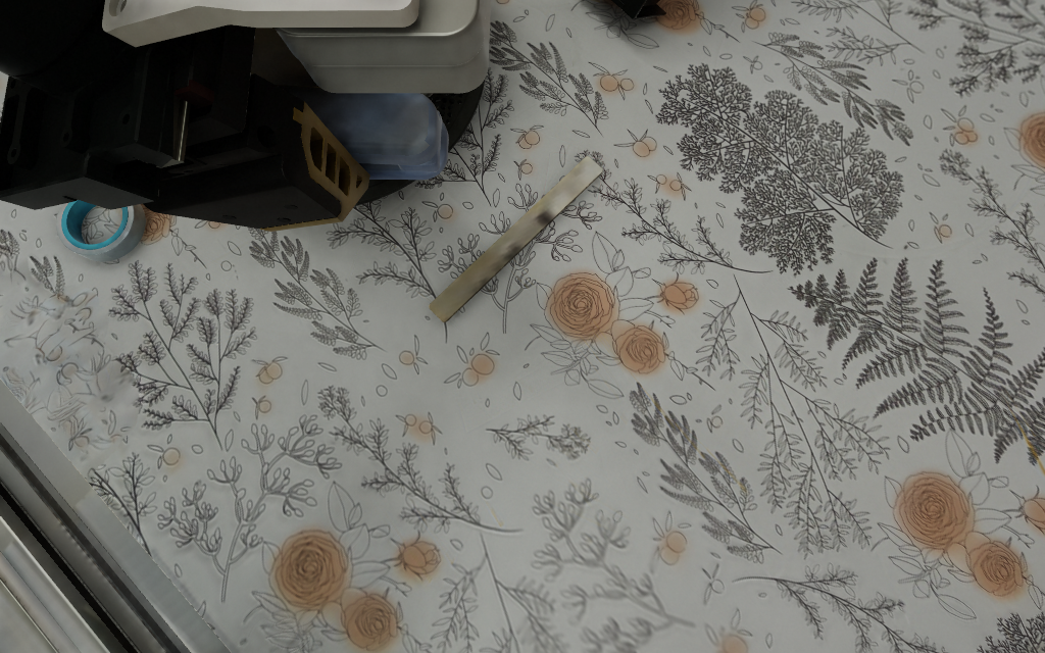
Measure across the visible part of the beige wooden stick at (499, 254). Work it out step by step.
Real size ≈ 13.0 cm
Edges: (435, 315), (596, 163)
Size in the image = √((596 − 435)² + (315 − 163)²) = 221 px
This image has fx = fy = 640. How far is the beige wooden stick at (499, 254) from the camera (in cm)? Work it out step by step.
Depth = focal length × real size ÷ size in the image = 640 × 13.0 ÷ 221 = 37.6 cm
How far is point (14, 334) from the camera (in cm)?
35.7
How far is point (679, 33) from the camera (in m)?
0.401
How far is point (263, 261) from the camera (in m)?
0.367
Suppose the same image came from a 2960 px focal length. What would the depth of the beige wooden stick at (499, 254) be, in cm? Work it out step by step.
Depth = focal length × real size ÷ size in the image = 2960 × 13.0 ÷ 221 = 174.1 cm
